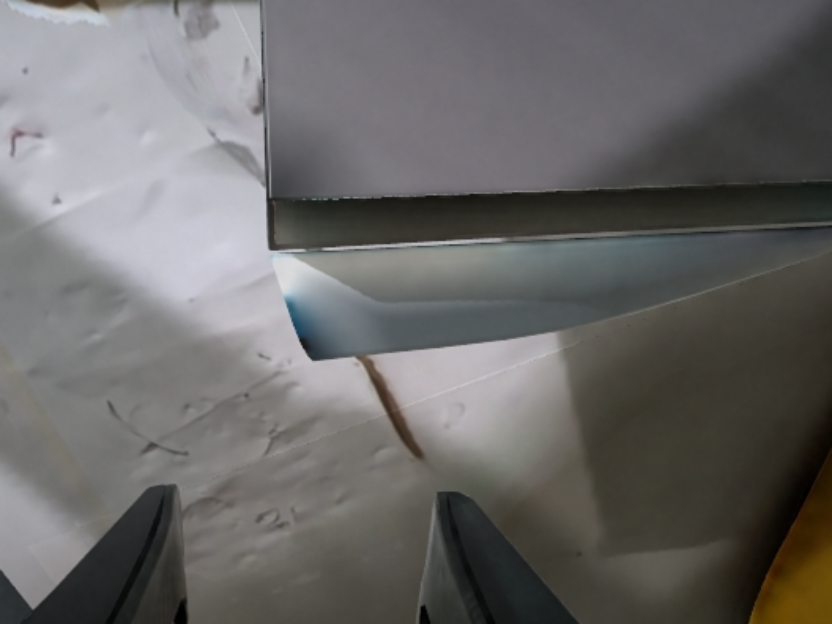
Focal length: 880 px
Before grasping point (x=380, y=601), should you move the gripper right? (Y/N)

Y

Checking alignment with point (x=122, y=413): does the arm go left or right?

left

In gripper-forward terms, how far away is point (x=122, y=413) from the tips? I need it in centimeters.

13.8 cm

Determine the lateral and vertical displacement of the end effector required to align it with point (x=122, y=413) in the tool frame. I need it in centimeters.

left by 5.6 cm; down by 8.9 cm

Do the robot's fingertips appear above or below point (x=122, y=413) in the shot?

below

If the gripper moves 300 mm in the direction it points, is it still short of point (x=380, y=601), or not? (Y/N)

N

